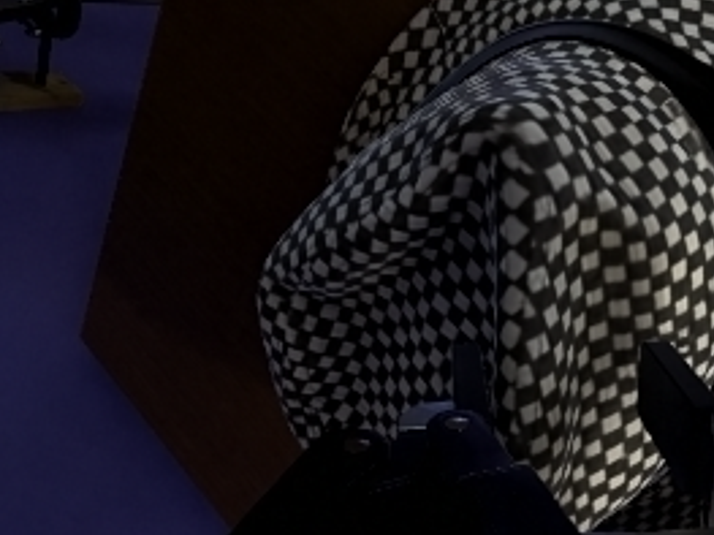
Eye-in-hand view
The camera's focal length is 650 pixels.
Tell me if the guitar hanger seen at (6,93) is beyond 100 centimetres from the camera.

No

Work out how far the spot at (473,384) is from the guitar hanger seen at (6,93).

It's about 78.1 centimetres.

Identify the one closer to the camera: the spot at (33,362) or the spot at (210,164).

I'd say the spot at (210,164).

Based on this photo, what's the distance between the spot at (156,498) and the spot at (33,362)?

roughly 15.3 centimetres

